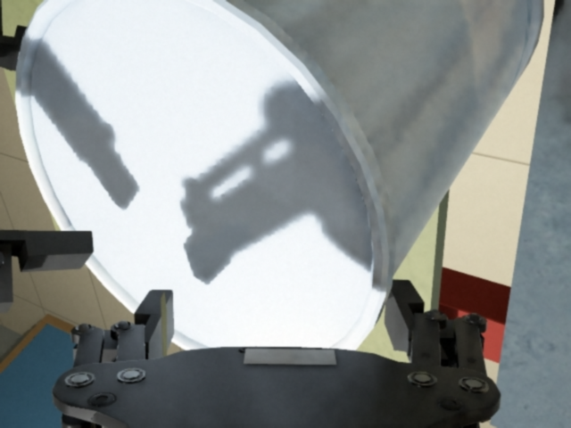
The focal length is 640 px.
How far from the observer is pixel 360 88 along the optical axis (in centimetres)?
16.1

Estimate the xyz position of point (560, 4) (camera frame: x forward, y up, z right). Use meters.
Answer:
(0.301, 0.098, 0.129)

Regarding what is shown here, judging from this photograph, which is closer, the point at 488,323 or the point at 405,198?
the point at 405,198

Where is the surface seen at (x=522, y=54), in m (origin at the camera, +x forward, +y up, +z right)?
(0.279, 0.069, 0.103)

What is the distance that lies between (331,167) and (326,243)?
0.025 meters

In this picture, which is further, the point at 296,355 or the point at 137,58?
the point at 137,58

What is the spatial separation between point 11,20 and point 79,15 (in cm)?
39.2

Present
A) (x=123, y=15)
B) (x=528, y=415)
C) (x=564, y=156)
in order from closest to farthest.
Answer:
(x=123, y=15)
(x=564, y=156)
(x=528, y=415)

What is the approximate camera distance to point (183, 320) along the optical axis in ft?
0.760

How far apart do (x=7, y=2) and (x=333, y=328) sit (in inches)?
17.53

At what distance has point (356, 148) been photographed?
5.87 inches

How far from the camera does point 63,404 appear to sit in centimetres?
12.3

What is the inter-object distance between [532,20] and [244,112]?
0.591 ft

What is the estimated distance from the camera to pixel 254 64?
155mm

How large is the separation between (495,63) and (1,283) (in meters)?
0.186

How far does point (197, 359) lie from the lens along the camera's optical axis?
0.140 metres

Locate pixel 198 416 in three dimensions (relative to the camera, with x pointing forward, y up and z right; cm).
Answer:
(11.8, -3.7, -1.6)

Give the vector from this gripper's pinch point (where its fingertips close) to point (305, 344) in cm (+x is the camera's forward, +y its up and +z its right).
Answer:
(0.0, -1.2, 0.8)

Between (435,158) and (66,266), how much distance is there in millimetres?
119

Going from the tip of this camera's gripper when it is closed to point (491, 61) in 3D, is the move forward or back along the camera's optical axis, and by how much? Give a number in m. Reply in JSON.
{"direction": "forward", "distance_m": 0.033}

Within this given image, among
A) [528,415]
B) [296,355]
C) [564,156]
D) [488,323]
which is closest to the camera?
[296,355]

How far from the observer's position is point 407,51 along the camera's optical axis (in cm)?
18.3

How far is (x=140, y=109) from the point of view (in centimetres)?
18.5

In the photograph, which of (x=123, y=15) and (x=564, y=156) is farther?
(x=564, y=156)

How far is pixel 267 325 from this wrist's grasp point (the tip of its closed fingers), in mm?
10

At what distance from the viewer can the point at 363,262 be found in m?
0.170

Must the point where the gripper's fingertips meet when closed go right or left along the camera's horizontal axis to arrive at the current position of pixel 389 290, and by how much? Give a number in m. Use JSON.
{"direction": "right", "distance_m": 0.030}
